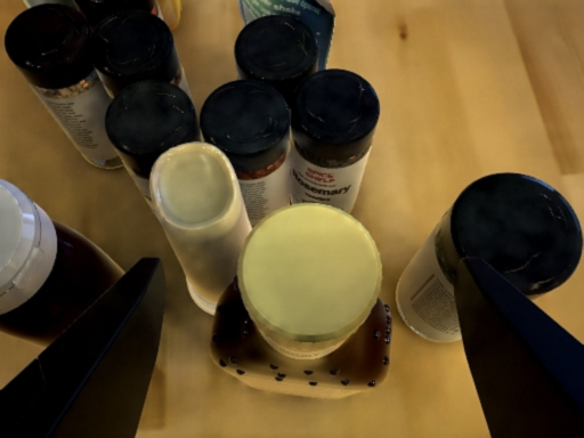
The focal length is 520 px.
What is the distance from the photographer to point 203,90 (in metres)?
0.40

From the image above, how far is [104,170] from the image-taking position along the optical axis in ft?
1.21

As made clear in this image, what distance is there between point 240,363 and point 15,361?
0.655 feet

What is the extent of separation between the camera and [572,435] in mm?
77

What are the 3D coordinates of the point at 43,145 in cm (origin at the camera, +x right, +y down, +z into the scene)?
(-18.0, -5.3, 37.7)

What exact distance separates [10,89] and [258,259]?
35.3 cm

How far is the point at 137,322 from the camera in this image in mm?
99

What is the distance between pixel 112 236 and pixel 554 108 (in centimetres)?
33.6

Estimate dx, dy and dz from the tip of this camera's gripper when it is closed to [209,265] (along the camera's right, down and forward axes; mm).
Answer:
(-40, 7, 104)

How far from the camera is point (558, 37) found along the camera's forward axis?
0.42m

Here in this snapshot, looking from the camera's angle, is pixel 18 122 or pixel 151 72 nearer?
pixel 151 72

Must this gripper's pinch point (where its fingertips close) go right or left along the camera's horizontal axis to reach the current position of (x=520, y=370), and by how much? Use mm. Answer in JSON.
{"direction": "right", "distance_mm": 35}

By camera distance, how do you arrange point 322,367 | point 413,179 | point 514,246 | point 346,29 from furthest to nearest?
point 346,29 → point 413,179 → point 514,246 → point 322,367

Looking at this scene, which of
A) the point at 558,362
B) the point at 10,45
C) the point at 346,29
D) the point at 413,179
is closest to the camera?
the point at 558,362

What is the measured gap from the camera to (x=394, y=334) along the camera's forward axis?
1.070 ft

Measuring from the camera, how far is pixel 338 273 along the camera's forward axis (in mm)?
128

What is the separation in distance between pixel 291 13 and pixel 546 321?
0.23 metres

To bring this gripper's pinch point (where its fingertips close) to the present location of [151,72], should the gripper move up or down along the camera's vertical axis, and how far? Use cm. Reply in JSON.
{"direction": "up", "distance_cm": 8.8}

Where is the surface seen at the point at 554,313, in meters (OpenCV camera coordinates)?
(0.168, 0.060, 0.332)

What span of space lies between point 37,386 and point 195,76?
35.0 centimetres

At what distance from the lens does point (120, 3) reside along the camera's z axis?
0.922 ft

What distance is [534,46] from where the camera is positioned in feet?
1.35

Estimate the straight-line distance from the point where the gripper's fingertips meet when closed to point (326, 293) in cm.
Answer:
1.0

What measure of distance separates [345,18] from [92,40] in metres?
0.22

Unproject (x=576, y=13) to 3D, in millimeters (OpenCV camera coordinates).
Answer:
(234, -169, 426)

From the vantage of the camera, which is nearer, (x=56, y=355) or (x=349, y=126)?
(x=56, y=355)
